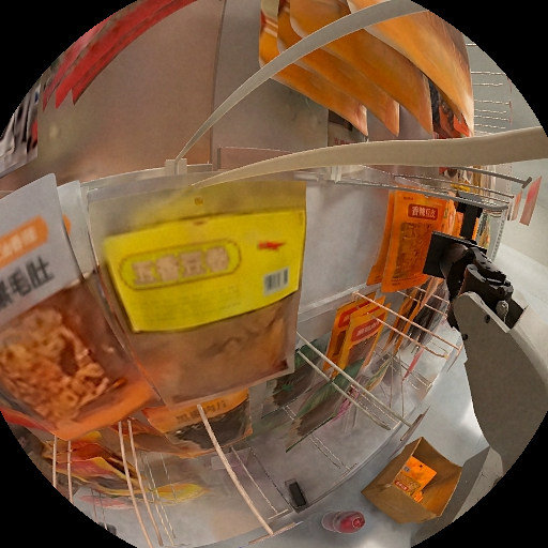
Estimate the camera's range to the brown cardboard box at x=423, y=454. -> 16.9 inches
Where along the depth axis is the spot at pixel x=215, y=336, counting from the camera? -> 6.8 inches
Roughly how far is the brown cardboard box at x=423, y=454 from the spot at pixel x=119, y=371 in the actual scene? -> 37.2 inches
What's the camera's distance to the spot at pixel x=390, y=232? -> 15.0 inches
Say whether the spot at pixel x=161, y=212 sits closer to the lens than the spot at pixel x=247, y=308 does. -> Yes
